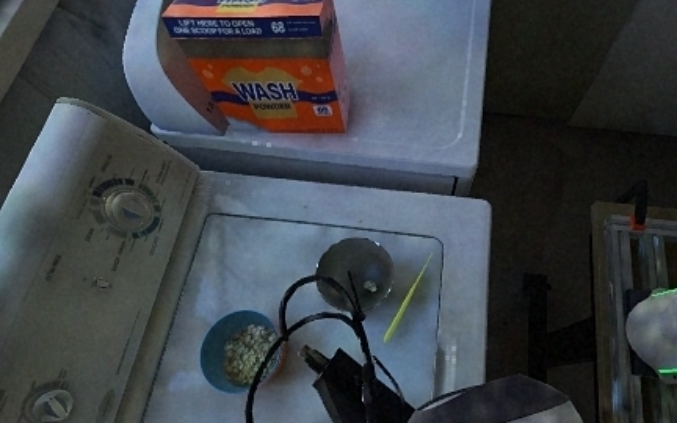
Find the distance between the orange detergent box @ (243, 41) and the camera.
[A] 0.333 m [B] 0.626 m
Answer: [B]
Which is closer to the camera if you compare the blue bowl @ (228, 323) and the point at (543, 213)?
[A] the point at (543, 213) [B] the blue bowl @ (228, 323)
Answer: [B]
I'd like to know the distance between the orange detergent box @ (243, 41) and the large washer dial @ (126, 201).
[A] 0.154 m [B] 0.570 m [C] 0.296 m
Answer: [C]
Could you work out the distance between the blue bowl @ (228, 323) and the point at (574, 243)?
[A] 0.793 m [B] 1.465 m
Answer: [B]
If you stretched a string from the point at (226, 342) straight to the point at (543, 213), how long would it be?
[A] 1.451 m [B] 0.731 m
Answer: [A]
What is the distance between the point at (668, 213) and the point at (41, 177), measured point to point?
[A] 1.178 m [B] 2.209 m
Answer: [A]
